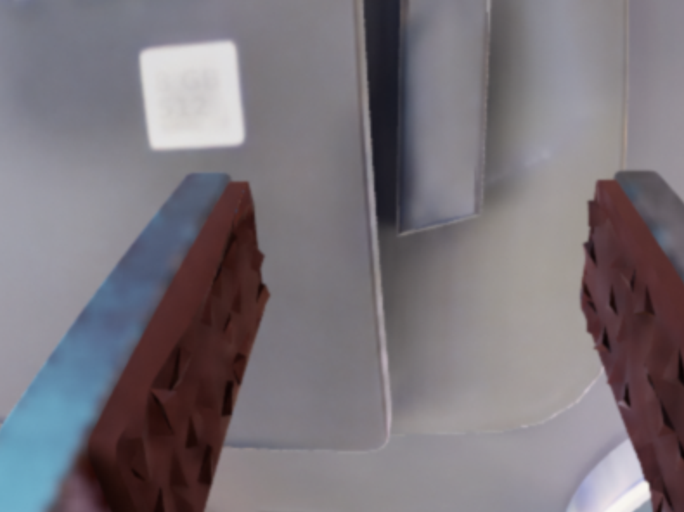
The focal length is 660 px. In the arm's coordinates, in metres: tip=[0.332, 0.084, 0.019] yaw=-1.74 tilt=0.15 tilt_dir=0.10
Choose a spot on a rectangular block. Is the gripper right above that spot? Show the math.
Rectangular block: pixel (437, 192)
Where the gripper would land: (429, 143)
Error right in the image ≈ 0.002 m
Error up in the image ≈ -0.009 m
Image right, in the arm's axes = (cos(yaw), sin(yaw)) = (cos(-1.74), sin(-1.74)) = (-0.168, -0.986)
Image up, in the arm's axes = (-sin(yaw), cos(yaw)) = (0.986, -0.168)
Move = error right · image right + error up · image up = 0.002 · (-0.168, -0.986) + (-0.009) · (0.986, -0.168) = (-0.009, 0.000) m
Goal = tip + move = (0.332, 0.084) + (-0.009, 0.000) = (0.323, 0.084) m
Distance to move = √((-0.009)² + 0.000²) = 0.009 m
Lined up (within 0.02 m)? 0.009 < 0.02, so yes
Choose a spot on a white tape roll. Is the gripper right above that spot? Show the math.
White tape roll: pixel (605, 505)
Where the gripper would land: (429, 143)
Error right in the image ≈ 0.047 m
Error up in the image ≈ -0.102 m
Image right, in the arm's axes = (cos(yaw), sin(yaw)) = (cos(-1.74), sin(-1.74)) = (-0.168, -0.986)
Image up, in the arm's axes = (-sin(yaw), cos(yaw)) = (0.986, -0.168)
Move = error right · image right + error up · image up = 0.047 · (-0.168, -0.986) + (-0.102) · (0.986, -0.168) = (-0.108, -0.029) m
Goal = tip + move = (0.332, 0.084) + (-0.108, -0.029) = (0.224, 0.055) m
Distance to move = √((-0.108)² + (-0.029)²) = 0.112 m
Lined up (within 0.02 m)? 0.112 ≥ 0.02, so no
